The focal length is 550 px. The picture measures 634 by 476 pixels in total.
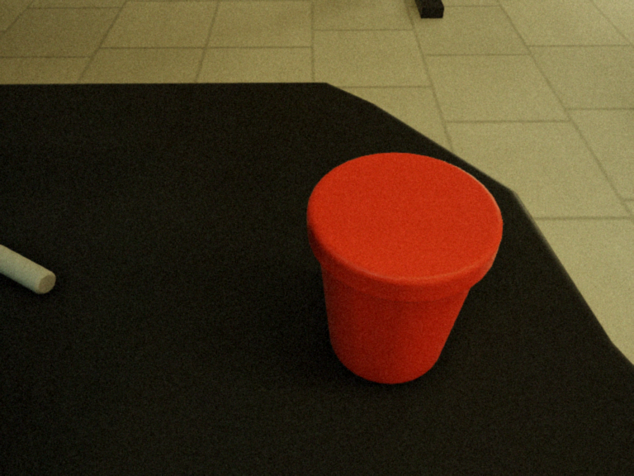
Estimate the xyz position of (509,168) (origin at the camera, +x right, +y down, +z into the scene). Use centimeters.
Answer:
(41.9, -15.0, 120.0)

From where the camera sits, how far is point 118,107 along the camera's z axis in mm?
327

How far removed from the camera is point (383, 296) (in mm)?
150

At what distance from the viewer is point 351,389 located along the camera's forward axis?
0.637 ft

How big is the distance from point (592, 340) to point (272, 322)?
122 mm

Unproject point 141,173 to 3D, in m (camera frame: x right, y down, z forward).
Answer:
(-0.090, -0.033, 0.282)

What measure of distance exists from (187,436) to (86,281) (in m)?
0.09

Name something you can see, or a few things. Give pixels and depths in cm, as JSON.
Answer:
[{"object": "pale cylindrical rod", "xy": [12, 266], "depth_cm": 22.3}, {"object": "red lidded tub", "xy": [387, 235], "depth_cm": 15.6}]

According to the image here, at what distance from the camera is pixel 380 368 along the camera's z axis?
186mm

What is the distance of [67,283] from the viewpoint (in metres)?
0.23

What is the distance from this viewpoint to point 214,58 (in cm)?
156.5

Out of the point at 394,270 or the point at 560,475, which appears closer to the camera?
the point at 394,270

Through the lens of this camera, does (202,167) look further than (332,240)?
Yes

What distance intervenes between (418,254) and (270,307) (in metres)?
0.09

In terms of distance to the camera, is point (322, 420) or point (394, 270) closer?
point (394, 270)

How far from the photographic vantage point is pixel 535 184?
1.16m

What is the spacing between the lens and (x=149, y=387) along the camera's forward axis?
0.640 feet

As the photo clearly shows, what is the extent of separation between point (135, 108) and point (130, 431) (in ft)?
0.67
